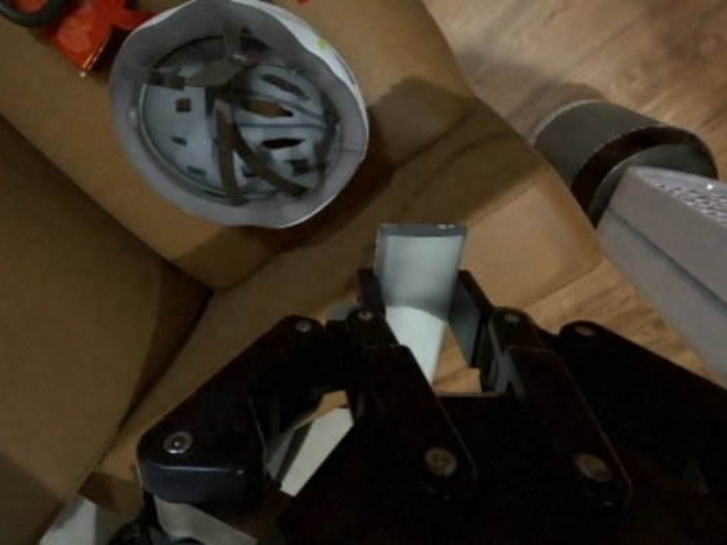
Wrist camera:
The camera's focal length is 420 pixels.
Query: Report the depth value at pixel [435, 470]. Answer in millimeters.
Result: 70
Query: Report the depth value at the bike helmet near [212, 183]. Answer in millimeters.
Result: 467
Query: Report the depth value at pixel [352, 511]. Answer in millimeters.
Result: 69
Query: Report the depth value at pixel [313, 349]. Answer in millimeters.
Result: 113
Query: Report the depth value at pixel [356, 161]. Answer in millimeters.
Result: 420
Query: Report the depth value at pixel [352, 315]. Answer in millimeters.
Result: 124
